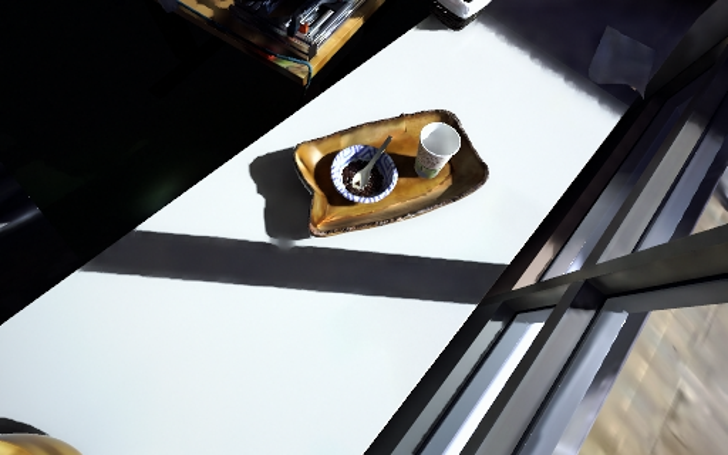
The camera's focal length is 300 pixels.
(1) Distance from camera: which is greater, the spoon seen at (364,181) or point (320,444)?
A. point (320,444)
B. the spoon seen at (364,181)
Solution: B
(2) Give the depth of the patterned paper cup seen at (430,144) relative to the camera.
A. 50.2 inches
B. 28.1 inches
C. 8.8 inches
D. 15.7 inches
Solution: B
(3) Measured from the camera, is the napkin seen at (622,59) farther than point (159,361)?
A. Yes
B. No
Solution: A
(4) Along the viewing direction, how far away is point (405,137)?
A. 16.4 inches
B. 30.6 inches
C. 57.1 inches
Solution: B
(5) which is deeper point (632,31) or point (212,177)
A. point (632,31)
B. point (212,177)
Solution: A
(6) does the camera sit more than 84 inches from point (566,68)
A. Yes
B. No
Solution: B
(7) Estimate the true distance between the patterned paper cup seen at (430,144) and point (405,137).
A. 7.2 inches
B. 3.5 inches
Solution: B
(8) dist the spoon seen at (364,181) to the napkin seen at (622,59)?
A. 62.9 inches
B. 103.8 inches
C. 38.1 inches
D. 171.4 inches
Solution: C
